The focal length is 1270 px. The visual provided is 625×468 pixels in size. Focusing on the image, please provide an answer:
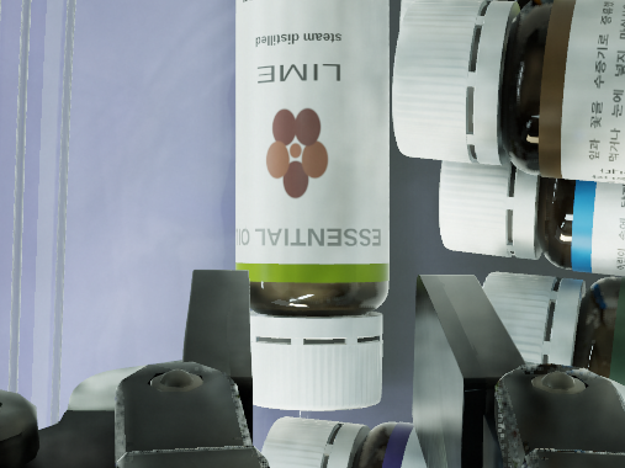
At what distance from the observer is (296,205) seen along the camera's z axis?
0.609 ft

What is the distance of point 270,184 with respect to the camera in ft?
0.614

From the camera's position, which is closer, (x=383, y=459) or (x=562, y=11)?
(x=562, y=11)

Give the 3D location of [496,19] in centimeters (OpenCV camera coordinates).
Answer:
(2.3, -2.7, 16.3)

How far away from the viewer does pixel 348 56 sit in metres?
0.187

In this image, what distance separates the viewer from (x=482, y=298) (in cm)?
15.7

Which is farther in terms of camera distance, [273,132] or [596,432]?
[273,132]

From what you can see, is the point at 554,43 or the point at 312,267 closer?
the point at 554,43

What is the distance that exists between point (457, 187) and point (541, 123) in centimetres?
2.4

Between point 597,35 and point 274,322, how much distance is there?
0.063 m

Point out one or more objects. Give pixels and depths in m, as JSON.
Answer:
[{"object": "white bottle", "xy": [338, 212], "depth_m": 0.186}]

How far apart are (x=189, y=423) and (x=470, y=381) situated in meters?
0.033

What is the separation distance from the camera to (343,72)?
18.6cm

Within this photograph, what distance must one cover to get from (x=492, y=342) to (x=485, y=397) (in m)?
0.011

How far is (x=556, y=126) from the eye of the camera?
0.158 m

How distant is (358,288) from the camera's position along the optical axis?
188 mm

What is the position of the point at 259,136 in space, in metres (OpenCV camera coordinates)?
(-0.008, -0.015, 0.189)

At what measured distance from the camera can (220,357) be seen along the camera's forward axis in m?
0.136
